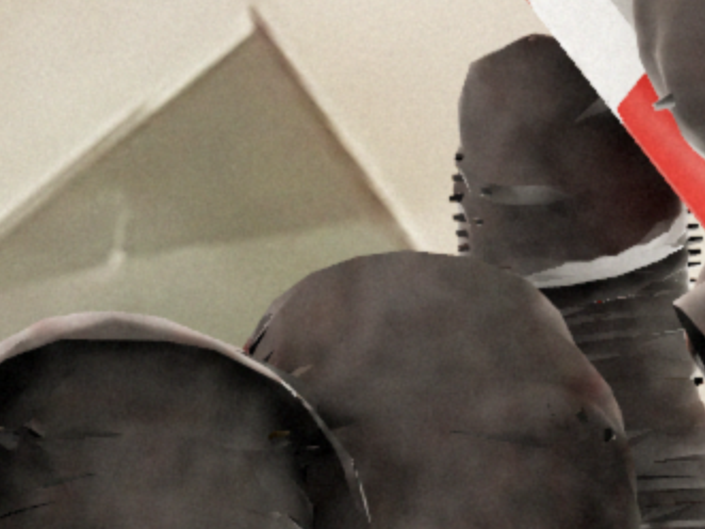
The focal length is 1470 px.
Measure the straight-line distance from point <177, 446> to point <105, 393>. Report lengths in mm.
Answer:
4 millimeters
Give the 3D distance separating point <605, 481> and point <416, 263>. Report lengths in mm.
Answer:
15 millimeters
At what distance from the camera does point <605, 481> appear? Report lengths in mm.
Answer:
71 millimeters
